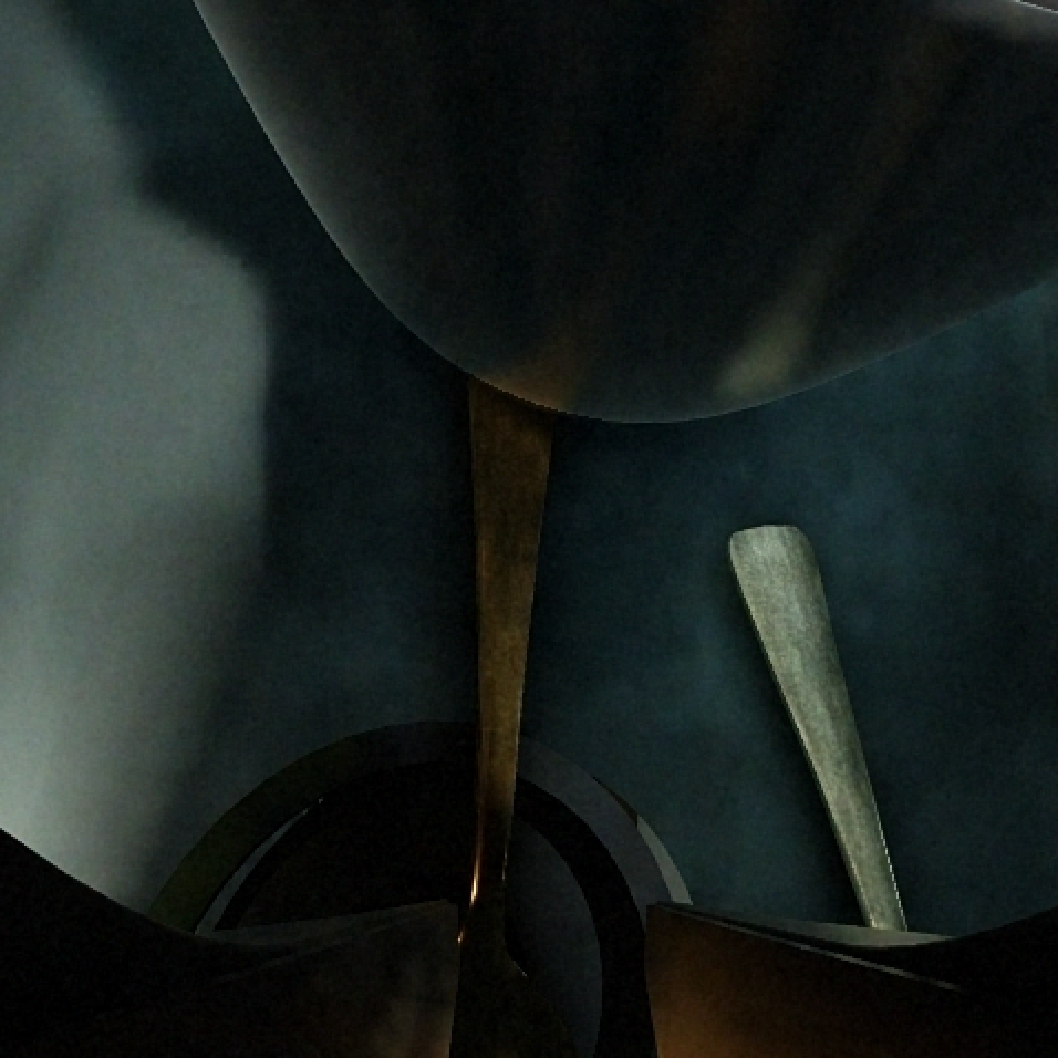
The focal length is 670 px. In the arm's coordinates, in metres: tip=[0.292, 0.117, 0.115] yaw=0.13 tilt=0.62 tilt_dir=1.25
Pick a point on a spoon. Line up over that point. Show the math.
Spoon: pixel (505, 445)
Going straight down, the gripper lands at: (500, 884)
Error right in the image ≈ -0.005 m
Error up in the image ≈ 0.077 m
Image right, in the arm's axes = (cos(yaw), sin(yaw)) = (cos(0.13), sin(0.13)) = (0.992, 0.130)
Image up, in the arm's axes = (-sin(yaw), cos(yaw)) = (-0.130, 0.992)
Move = error right × image right + error up × image up = -0.005 × (0.992, 0.130) + 0.077 × (-0.130, 0.992) = (-0.015, 0.076) m
Goal = tip + move = (0.292, 0.117) + (-0.015, 0.076) = (0.277, 0.193) m
Length of the move = √((-0.015)² + 0.076²) = 0.077 m
Lined up to begin with (within 0.02 m)? 0.077 ≥ 0.02, so no
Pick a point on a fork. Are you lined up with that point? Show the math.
Fork: pixel (837, 769)
Going straight down, the gripper lands at: (500, 884)
Error right in the image ≈ 0.060 m
Error up in the image ≈ 0.019 m
Image right, in the arm's axes = (cos(yaw), sin(yaw)) = (cos(0.13), sin(0.13)) = (0.992, 0.130)
Image up, in the arm's axes = (-sin(yaw), cos(yaw)) = (-0.130, 0.992)
Move = error right × image right + error up × image up = 0.060 × (0.992, 0.130) + 0.019 × (-0.130, 0.992) = (0.057, 0.027) m
Goal = tip + move = (0.292, 0.117) + (0.057, 0.027) = (0.349, 0.144) m
Length of the move = √(0.057² + 0.027²) = 0.063 m
Lined up (within 0.02 m)? 0.063 ≥ 0.02, so no
